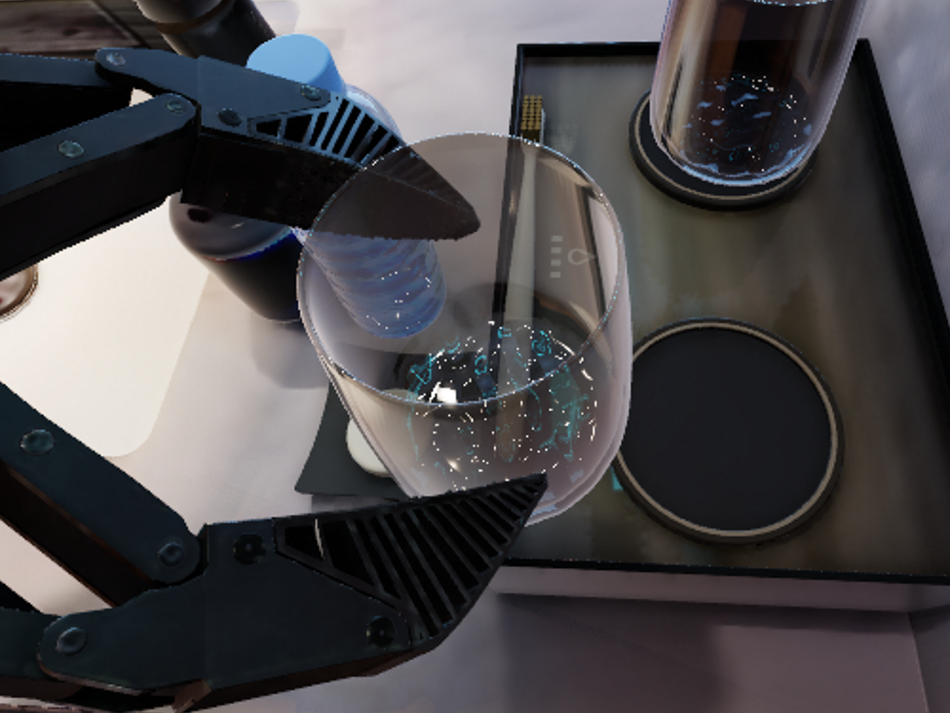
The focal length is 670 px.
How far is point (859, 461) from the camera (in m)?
0.246
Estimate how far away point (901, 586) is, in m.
0.225
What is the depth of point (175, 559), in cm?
10.0
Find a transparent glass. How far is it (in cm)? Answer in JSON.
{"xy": [734, 21], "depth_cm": 23.4}
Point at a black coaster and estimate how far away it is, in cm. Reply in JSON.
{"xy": [717, 472], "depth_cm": 24.3}
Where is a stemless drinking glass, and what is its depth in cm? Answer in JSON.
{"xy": [493, 295], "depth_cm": 22.6}
